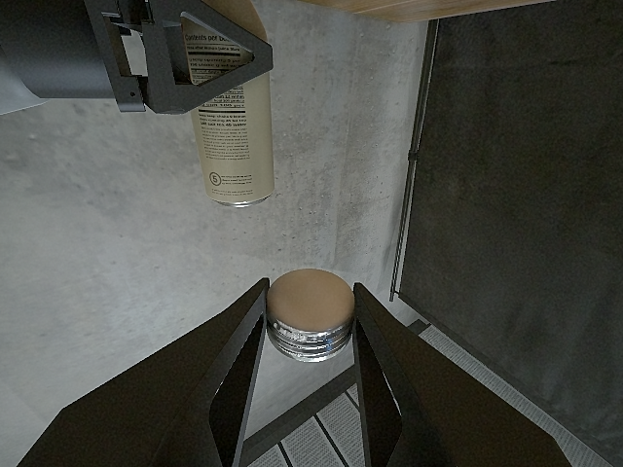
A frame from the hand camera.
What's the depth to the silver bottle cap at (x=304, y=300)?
Approx. 10.6 cm
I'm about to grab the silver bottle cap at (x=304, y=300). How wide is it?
Approx. 3.6 cm
